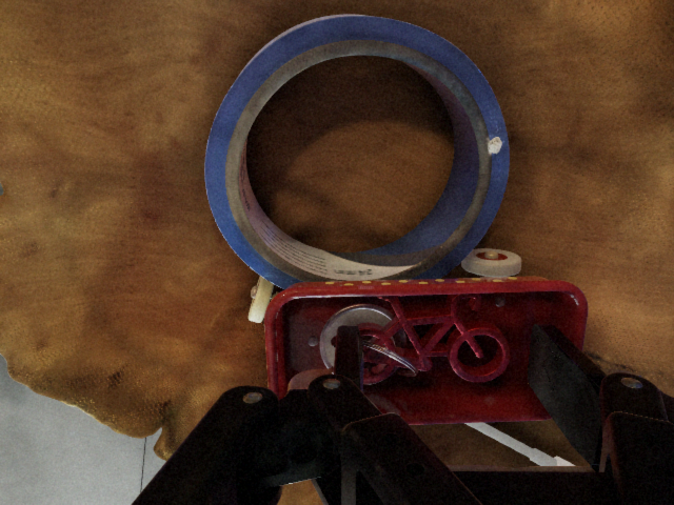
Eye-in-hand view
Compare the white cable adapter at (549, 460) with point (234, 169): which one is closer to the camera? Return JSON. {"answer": "point (234, 169)"}
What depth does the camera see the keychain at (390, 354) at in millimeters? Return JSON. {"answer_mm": 155}
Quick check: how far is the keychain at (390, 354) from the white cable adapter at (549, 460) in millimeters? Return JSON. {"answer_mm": 100}
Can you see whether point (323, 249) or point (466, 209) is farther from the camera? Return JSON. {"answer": "point (323, 249)"}
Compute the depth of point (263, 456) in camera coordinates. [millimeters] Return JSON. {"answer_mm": 110}
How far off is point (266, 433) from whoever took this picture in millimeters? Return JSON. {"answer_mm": 109}
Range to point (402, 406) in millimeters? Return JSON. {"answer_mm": 166}
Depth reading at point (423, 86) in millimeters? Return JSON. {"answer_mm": 170}
